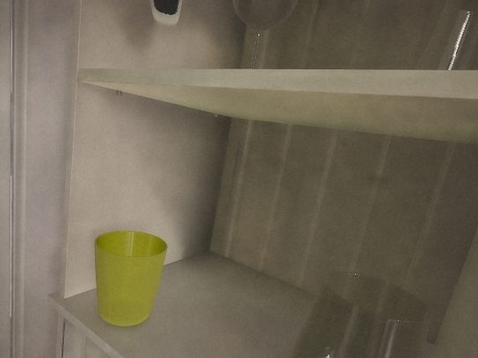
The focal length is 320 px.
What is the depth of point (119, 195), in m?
0.392
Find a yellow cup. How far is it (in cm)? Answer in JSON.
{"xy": [126, 254], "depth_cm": 37.5}
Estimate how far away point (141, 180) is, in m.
0.414
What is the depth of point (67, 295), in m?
0.369
